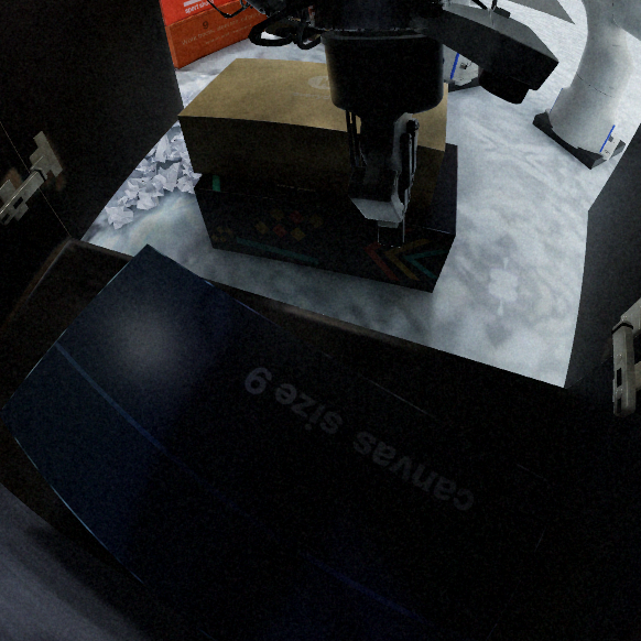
Input: farther from camera: the paper scrap seen at 144,194 or the tan cardboard shoe box seen at 306,164?
Output: the paper scrap
Input: Is the black patterned shoe box seen at 410,262 in excess of 300 millimeters from the lens?
Output: yes
Input: Checking: how far is the surface at 163,139 from my camera right now, in mm?
Output: 628 millimeters
Input: Would you say the surface at 275,319 sits under 200 millimeters away from the camera?
Output: no
Input: What's the range from the camera to the surface at 105,514, in mm?
Output: 170 millimeters
Input: Check which of the surface at 541,177 and the surface at 454,69 is farther from the camera.
Output: the surface at 454,69
Input: Which has the larger distance to the camera, the surface at 213,524 or the surface at 159,117?
Output: the surface at 159,117
